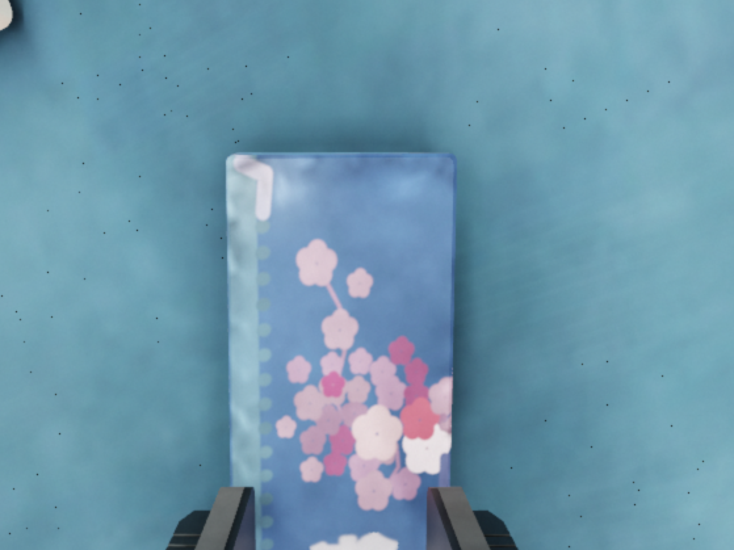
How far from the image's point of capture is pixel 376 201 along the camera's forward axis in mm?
161

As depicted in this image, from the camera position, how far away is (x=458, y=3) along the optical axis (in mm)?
191

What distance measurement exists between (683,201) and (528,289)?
0.046m

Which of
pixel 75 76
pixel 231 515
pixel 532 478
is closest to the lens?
pixel 231 515

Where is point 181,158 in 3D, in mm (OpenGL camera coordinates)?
(-48, 30, -193)

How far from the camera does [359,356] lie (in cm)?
16.5

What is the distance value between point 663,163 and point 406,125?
0.222 ft

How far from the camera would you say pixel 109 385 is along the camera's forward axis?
0.200m

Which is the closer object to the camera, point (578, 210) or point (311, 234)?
point (311, 234)

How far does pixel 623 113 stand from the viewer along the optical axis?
0.197m

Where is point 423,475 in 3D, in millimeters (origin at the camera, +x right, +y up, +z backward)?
(12, -45, -170)

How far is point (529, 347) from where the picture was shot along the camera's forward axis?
0.671 ft

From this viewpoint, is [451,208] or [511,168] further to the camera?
[511,168]

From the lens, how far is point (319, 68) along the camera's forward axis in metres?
0.191

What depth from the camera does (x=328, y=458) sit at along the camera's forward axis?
16.8cm

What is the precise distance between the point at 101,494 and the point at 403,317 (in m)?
0.103

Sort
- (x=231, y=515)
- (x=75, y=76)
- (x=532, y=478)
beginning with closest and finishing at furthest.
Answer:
(x=231, y=515)
(x=75, y=76)
(x=532, y=478)

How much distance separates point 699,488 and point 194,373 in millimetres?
141

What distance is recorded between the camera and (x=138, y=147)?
0.629 feet

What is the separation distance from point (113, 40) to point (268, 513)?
0.400ft

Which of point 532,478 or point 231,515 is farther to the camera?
point 532,478

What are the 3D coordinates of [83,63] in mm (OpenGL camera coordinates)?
(-72, 54, -188)
